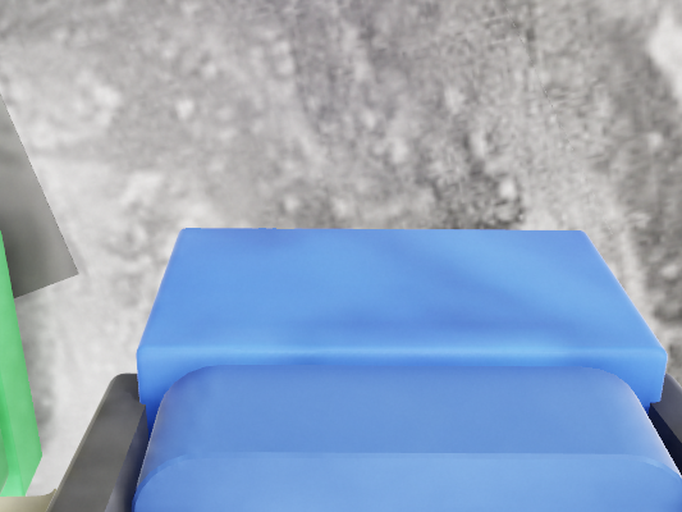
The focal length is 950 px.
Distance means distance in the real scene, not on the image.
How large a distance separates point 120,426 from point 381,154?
0.396 feet

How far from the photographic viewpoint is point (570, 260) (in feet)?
0.446

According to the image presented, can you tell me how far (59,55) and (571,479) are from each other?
0.495ft

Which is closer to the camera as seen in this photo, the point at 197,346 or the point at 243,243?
the point at 197,346

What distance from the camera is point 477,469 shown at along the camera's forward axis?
97 millimetres

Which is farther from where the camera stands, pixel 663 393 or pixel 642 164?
pixel 642 164

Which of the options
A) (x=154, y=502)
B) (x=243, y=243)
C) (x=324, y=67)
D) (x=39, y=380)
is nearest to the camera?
(x=154, y=502)

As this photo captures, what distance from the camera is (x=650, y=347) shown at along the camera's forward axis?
0.370ft

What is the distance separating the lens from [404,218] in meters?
0.222

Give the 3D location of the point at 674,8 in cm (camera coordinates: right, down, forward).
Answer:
(7.2, -5.3, 20.6)

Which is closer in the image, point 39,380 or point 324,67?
point 324,67

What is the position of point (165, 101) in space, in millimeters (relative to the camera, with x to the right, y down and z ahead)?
(-39, -34, 209)

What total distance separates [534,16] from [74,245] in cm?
11.5

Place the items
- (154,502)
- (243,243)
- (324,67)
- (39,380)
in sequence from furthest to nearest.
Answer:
(39,380) > (324,67) > (243,243) > (154,502)

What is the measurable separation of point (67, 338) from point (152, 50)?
0.241 ft

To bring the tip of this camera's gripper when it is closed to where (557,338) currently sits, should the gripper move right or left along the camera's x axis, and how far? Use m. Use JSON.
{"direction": "right", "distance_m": 0.019}

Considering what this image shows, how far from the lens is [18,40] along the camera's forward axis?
0.665 feet

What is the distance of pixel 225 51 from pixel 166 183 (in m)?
0.033

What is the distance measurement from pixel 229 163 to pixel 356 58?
3.7 centimetres

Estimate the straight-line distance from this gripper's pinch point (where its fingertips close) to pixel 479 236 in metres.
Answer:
0.032

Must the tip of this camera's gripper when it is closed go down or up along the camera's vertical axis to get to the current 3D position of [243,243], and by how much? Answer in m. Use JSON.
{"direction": "up", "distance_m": 0.026}

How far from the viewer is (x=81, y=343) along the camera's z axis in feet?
0.756

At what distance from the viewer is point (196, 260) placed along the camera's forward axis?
0.134 meters

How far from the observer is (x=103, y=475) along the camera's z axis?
3.84 inches

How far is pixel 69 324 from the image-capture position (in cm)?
22.8

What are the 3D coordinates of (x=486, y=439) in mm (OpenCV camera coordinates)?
(15, 19, 99)

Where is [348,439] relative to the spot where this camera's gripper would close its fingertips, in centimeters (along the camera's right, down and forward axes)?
(-0.6, -0.5, -3.6)
